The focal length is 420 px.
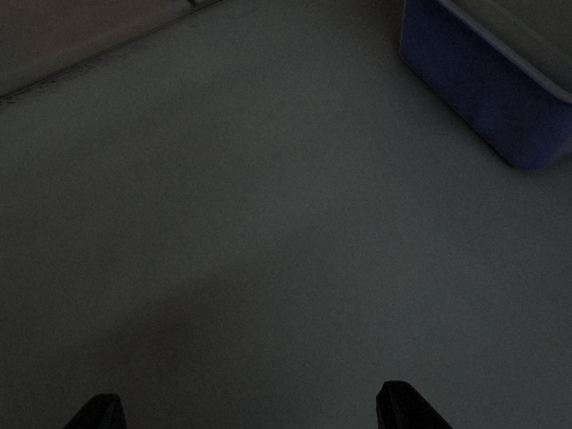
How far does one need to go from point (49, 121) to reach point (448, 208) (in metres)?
0.290

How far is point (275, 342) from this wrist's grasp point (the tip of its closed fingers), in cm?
12.9

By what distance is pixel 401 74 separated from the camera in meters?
0.308

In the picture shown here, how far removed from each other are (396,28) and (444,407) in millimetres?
272

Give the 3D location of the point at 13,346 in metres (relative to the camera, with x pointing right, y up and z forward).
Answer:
(-0.153, -0.074, 0.235)

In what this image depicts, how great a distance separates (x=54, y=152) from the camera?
300mm

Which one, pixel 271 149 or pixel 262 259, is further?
pixel 271 149

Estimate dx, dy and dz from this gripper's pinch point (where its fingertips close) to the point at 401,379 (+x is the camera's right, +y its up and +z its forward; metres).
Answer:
(0.065, -0.038, 0.113)

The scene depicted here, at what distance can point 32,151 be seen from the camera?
0.989 feet

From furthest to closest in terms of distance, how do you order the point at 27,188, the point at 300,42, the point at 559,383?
the point at 300,42 → the point at 27,188 → the point at 559,383

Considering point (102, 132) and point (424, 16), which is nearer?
point (424, 16)

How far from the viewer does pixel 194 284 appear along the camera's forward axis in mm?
244

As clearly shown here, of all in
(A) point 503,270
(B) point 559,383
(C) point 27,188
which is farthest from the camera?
(C) point 27,188

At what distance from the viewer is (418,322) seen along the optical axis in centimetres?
22.3

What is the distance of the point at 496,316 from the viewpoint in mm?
222

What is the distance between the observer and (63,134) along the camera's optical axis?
30.7cm

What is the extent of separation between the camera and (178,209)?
0.269m

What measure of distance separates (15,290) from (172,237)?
97 mm

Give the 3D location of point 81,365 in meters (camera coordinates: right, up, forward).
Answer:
(-0.111, -0.082, 0.227)

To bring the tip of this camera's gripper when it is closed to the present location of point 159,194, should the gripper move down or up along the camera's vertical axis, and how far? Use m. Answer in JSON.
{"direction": "up", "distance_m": 0.059}

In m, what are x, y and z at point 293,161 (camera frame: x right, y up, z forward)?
(0.005, 0.036, 0.280)

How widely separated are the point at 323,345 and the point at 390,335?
0.036 metres

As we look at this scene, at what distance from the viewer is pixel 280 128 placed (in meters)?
0.294

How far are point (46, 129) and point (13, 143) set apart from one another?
25 millimetres

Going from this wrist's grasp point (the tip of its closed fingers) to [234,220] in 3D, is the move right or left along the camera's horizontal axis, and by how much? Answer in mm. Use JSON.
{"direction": "left", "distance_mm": 25}

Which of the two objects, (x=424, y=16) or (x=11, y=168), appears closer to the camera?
(x=424, y=16)

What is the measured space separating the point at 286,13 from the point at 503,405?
1.040 ft
